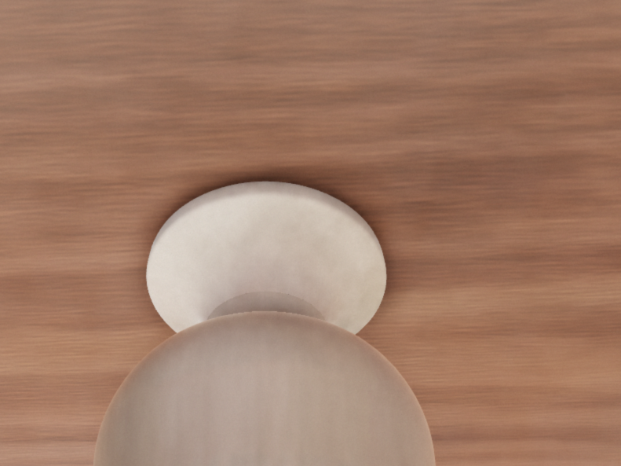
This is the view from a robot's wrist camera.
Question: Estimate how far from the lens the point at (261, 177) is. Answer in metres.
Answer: 0.142

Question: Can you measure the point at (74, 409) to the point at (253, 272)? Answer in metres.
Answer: 0.066

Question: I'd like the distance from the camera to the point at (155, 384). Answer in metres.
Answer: 0.111

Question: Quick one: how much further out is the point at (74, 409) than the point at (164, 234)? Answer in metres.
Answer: 0.039

